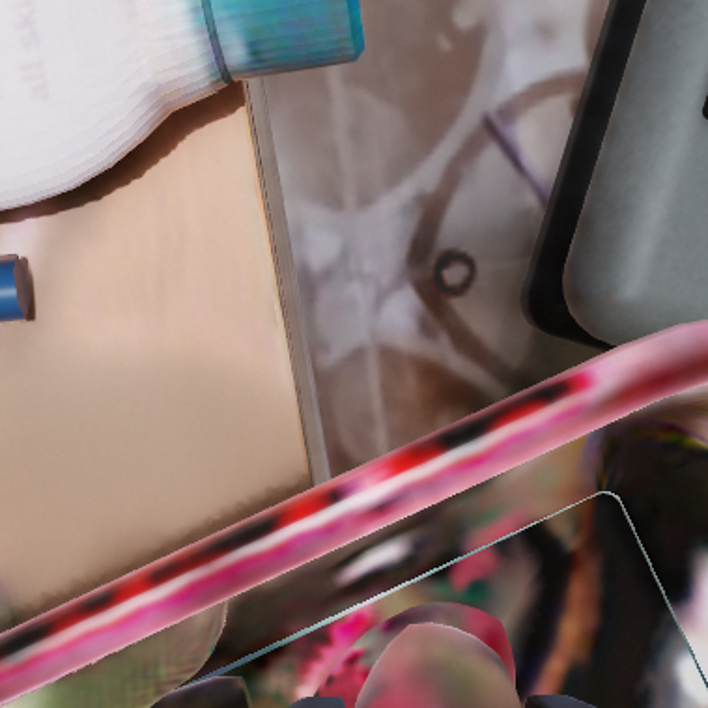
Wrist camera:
[request] How far apart are the spot at pixel <697, 682> and the spot at pixel <43, 169> in real space, point to point? No need to be exact.
[reply] 4 in
[request] Please determine whether the spot at pixel <589, 266> is closer to the camera than the spot at pixel <447, 525>. True or false?
[reply] false
[request] Please give distance of the spot at pixel <589, 266> from the spot at pixel <447, 525>. No need to be exact.
[reply] 25 in
